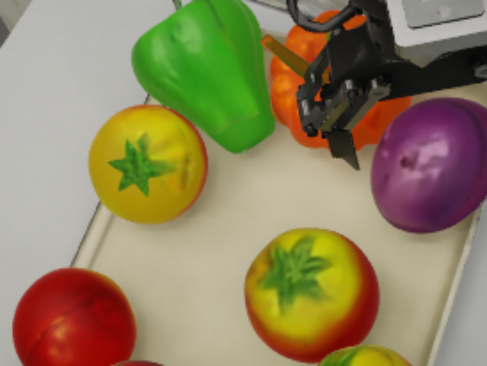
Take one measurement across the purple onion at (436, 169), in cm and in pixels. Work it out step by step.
True size ~ 7.7 cm
Opposite edges: (436, 98), (436, 232)
Apparent size = 232 - 98 = 134 px
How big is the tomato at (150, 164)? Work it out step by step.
True size ~ 7.2 cm
Opposite edges: (87, 164), (207, 164)
Apparent size = 207 - 87 = 120 px
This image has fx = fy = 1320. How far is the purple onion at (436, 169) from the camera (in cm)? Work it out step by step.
Distance = focal length * true size / apparent size = 1320 * 7.7 / 134 = 75.9 cm
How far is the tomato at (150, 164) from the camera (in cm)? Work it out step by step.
Distance = focal length * true size / apparent size = 1320 * 7.2 / 120 = 79.2 cm
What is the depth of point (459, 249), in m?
0.745
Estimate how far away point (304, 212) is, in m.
0.790
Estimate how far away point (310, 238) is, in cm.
71.7
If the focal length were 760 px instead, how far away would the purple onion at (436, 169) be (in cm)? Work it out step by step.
Distance = focal length * true size / apparent size = 760 * 7.7 / 134 = 43.7 cm
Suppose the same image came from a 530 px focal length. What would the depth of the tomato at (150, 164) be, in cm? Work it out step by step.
Distance = focal length * true size / apparent size = 530 * 7.2 / 120 = 31.8 cm
